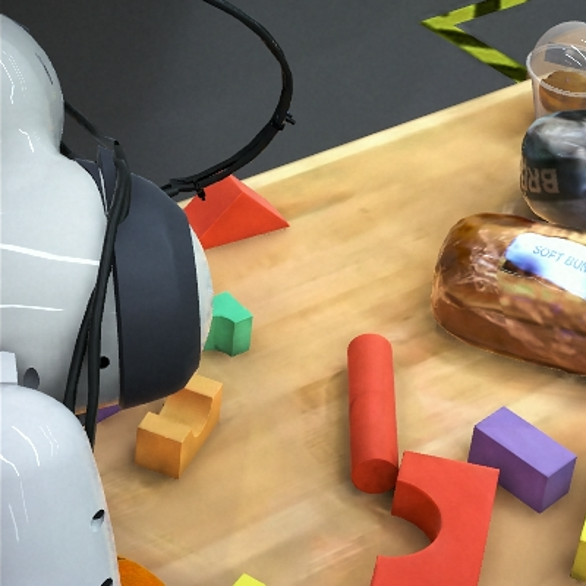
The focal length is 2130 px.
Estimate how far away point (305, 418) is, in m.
1.68
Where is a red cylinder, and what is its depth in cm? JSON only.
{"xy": [380, 432], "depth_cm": 162.3}
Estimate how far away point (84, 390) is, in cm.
94.3
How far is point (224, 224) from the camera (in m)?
1.82
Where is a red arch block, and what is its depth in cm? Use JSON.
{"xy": [440, 513], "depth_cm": 156.4}
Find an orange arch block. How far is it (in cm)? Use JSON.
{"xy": [172, 432], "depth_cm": 158.8}
